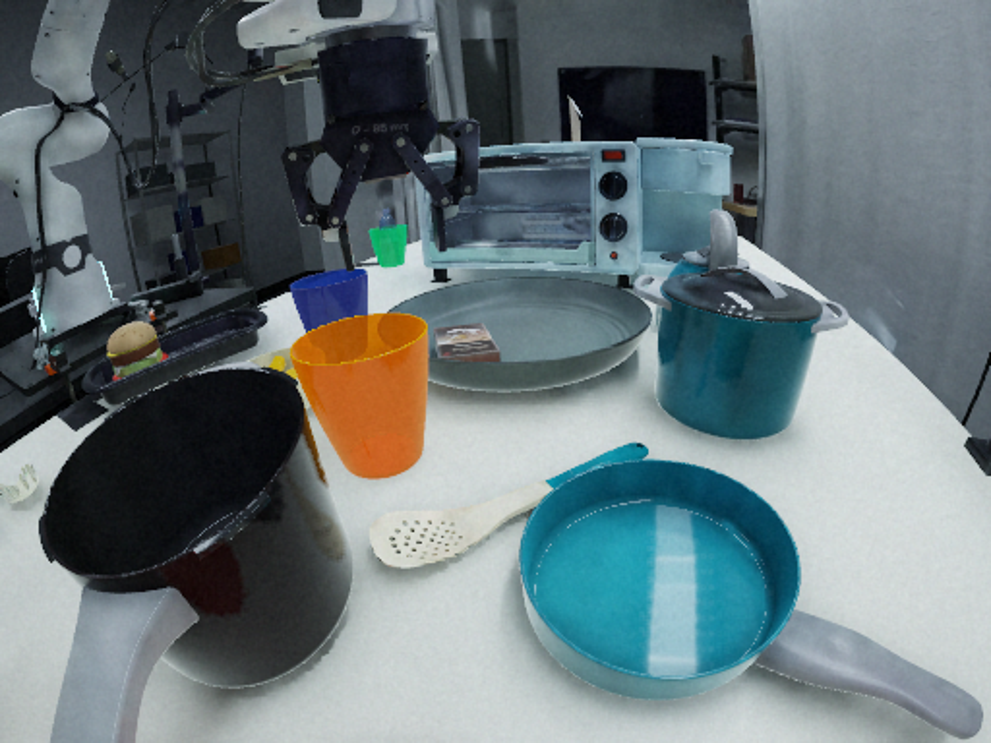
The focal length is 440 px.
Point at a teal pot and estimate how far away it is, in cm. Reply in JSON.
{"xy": [759, 368], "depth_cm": 21.9}
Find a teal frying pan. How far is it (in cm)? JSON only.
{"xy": [610, 598], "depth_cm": 15.6}
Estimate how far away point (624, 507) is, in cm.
20.4
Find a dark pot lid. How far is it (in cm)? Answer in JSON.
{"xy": [788, 302], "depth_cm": 22.0}
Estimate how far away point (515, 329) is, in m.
0.43
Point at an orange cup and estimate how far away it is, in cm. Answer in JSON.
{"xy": [357, 368], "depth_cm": 19.6}
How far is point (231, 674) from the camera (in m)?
0.10
